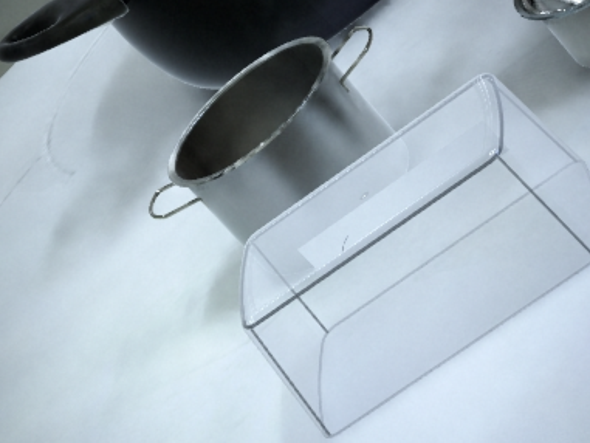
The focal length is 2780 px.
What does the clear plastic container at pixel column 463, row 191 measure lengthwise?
Approximately 153mm.
